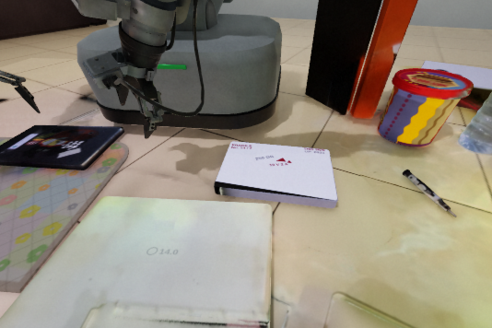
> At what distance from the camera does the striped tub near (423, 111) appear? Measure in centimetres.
54.7 cm
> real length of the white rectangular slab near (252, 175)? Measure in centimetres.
26.5 cm
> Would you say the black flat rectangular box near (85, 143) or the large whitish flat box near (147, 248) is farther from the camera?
the black flat rectangular box
